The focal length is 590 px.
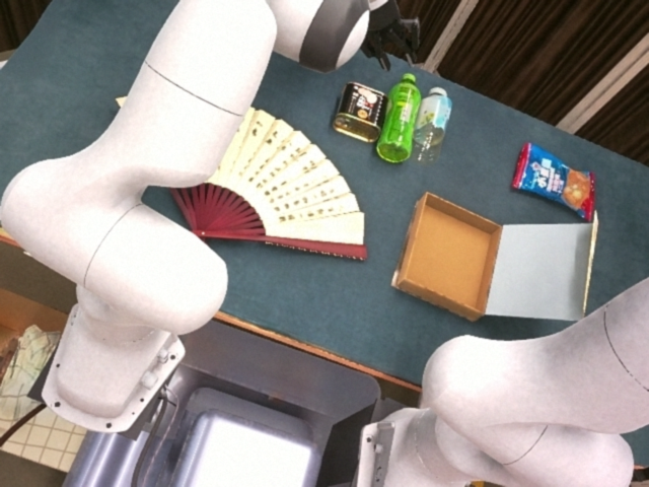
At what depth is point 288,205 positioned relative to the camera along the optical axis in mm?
1081

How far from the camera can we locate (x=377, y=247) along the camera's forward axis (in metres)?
1.12

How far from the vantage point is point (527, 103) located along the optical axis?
173.9cm

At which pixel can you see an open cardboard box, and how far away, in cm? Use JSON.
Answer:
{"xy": [441, 278], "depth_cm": 112.3}

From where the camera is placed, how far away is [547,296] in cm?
103.2

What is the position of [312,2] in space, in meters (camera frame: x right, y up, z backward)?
(-0.012, 0.242, -0.592)

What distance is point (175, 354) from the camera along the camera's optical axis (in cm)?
93.2

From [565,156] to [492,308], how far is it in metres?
0.49

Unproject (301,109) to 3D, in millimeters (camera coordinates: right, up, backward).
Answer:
(-47, 276, -1209)

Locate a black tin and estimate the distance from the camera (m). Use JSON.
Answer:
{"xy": [355, 106], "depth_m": 1.178}

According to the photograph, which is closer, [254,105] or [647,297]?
[647,297]

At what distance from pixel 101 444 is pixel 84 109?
64.7 cm

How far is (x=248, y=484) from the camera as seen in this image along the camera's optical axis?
86.0cm

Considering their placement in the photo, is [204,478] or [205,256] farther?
[204,478]

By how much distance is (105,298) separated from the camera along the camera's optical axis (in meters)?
0.61

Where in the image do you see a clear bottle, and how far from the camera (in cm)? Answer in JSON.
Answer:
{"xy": [428, 139], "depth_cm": 118.2}

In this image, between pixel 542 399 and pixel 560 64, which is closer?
pixel 542 399

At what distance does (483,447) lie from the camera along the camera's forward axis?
0.66 metres

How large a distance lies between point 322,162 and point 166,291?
1.997ft

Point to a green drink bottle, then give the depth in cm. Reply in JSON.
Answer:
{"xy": [406, 115], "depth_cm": 119.0}

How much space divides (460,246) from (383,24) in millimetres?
449
